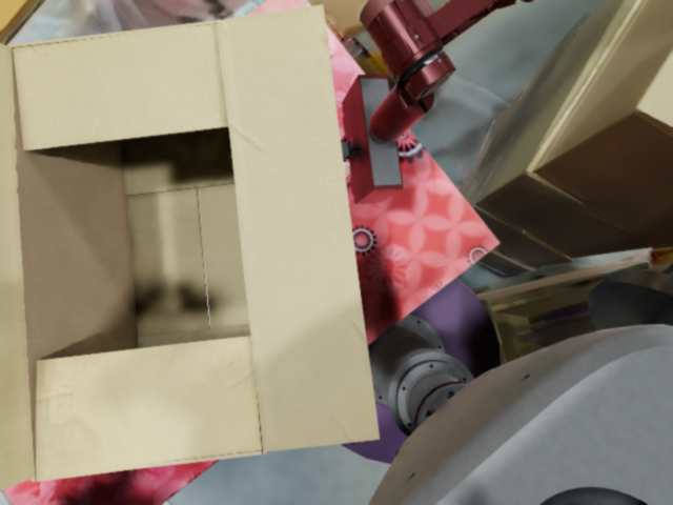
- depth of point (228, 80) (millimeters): 483
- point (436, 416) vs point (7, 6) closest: point (436, 416)
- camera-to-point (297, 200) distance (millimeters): 464
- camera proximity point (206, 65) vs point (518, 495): point (518, 495)
